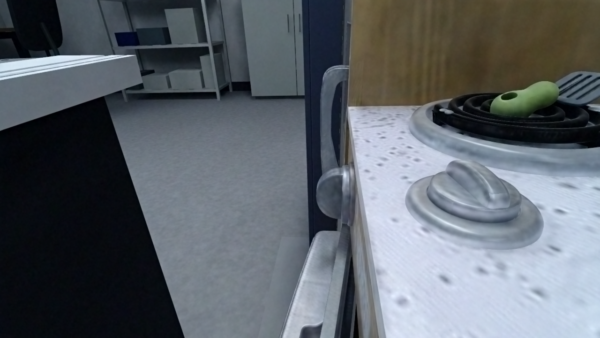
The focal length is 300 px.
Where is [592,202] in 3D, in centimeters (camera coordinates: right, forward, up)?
(13.4, 13.6, -1.5)

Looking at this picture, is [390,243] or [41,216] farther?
[41,216]

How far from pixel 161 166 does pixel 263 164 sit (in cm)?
57.2

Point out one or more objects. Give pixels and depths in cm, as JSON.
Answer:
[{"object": "green spatula", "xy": [523, 101], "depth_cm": 19.0}, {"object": "stove knob", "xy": [469, 196], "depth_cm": 12.3}, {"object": "panel knob", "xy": [335, 205], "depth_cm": 25.6}]

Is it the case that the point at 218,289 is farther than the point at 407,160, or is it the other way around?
the point at 218,289

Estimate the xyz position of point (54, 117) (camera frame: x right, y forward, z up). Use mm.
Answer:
(-148, 178, 31)

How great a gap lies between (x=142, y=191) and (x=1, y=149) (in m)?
1.386

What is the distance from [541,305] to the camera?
9.0cm

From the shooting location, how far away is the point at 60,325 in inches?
7.24

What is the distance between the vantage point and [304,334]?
9.06 inches

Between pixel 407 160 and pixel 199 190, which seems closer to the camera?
pixel 407 160

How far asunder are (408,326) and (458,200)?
2.31 inches

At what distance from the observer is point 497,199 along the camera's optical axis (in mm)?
114

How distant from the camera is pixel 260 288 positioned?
0.865m

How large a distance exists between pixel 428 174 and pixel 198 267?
0.930m

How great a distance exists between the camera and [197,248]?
3.376ft

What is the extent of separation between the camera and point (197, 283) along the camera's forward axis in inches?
35.02

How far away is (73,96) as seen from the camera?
6.58 inches
